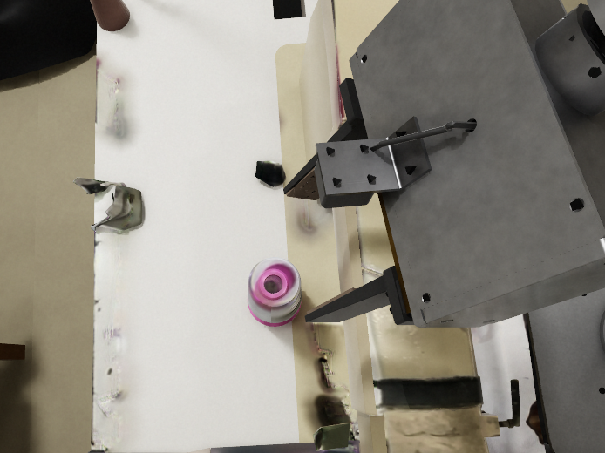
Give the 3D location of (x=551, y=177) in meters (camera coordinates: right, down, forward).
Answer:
(0.082, -0.016, 0.180)

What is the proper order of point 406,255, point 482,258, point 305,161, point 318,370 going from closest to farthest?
point 482,258, point 406,255, point 318,370, point 305,161

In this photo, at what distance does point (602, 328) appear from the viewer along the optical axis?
1028 mm

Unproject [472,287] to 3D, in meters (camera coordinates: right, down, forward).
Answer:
(0.064, 0.024, 0.200)

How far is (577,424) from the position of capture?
988 mm

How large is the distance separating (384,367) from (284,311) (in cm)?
15.7

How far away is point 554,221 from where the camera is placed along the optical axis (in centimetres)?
17.7

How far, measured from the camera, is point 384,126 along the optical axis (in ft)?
0.823

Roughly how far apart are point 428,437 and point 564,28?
257 millimetres

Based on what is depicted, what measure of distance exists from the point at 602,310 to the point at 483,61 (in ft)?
3.323

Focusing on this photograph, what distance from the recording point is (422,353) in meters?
0.353

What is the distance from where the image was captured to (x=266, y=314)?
0.507 meters

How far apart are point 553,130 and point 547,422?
38.47 inches

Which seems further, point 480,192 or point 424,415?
point 424,415

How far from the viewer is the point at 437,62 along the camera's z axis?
0.228 meters

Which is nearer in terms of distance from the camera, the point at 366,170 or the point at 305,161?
the point at 366,170

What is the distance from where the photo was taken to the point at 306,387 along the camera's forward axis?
1.817 feet
